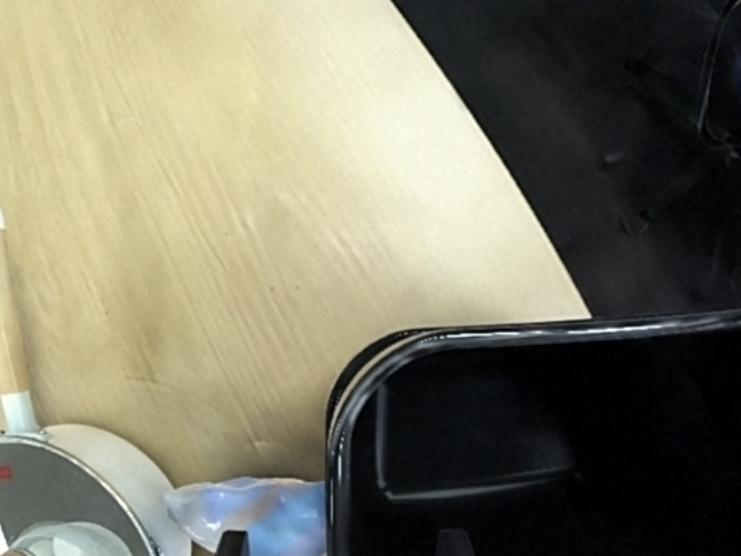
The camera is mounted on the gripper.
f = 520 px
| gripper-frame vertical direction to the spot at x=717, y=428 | Down. |
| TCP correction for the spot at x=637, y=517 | Right 16.4 centimetres, down 8.1 centimetres. |
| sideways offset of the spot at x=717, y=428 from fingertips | Right 18.0 centimetres. |
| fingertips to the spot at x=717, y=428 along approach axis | 5.7 centimetres. |
